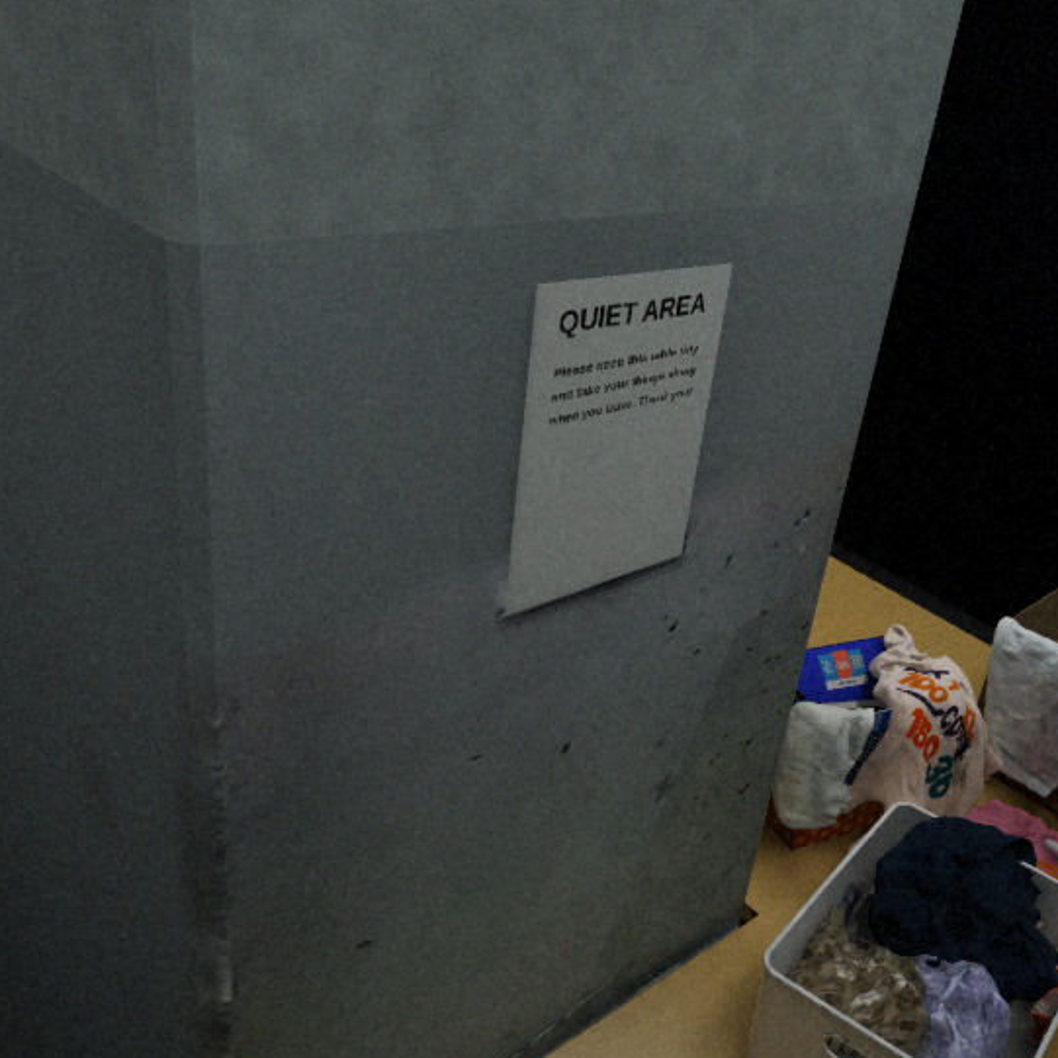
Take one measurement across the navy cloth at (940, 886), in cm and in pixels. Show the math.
Real span: about 20.2 cm
Endpoints: (878, 860), (1038, 929)
Span in pixels = sqrt((1038 - 878)^2 + (929 - 860)^2) = 174 px
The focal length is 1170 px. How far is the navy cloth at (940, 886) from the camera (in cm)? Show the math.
Depth = focal length * real span / span in pixels = 1170 * 20.2 / 174 = 135.8 cm
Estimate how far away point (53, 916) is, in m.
1.237
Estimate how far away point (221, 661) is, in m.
0.784
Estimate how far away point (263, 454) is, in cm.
73.7
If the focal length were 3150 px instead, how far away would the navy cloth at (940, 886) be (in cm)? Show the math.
Depth = focal length * real span / span in pixels = 3150 * 20.2 / 174 = 365.7 cm
